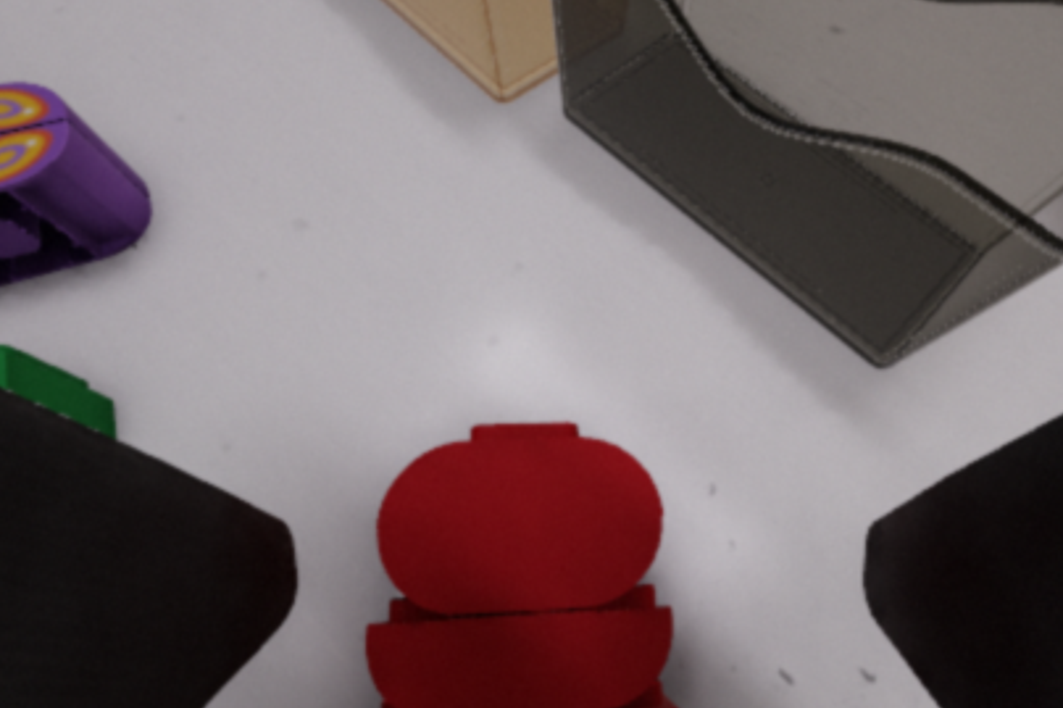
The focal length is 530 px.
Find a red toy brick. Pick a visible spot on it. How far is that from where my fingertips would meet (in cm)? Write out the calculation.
Where the fingertips would meet: pixel (571, 519), depth ≈ 7.6 cm
Red toy brick: pixel (509, 667), depth ≈ 10.8 cm
Forward = object depth - fingertip depth = 10.8 - 7.6 = 3.2 cm
Right of the fingertips ≈ -1.5 cm
Down from the fingertips ≈ 3.8 cm
Straight-line distance = √(forward² + right² + down²) = √(3.2² + (-1.5)² + 3.8²) = 5.2 cm
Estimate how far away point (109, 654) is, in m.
0.050
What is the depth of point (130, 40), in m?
0.202
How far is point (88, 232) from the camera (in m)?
0.164
